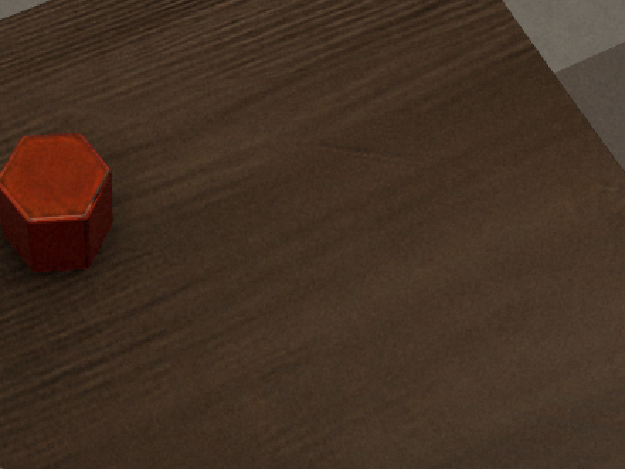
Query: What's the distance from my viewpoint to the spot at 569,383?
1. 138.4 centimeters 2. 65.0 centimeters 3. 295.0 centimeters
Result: 2
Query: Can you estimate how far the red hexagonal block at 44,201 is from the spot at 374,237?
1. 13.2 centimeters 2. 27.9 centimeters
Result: 1
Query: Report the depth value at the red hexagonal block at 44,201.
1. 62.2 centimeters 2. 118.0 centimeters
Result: 1
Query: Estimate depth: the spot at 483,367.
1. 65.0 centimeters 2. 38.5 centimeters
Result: 1
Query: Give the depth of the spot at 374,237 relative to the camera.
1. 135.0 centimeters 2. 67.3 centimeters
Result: 2
